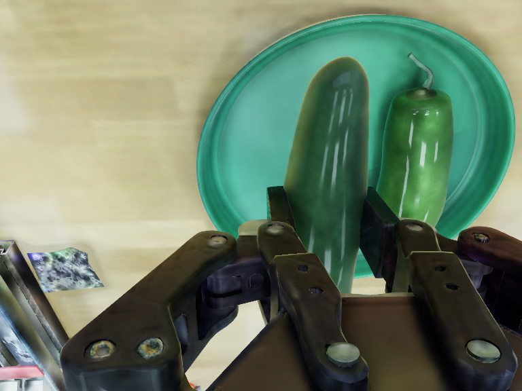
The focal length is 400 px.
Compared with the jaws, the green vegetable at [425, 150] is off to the right.
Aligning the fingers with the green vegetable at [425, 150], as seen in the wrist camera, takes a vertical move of 1 centimeter up.
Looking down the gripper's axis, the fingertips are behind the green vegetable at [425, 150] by 5 centimeters.
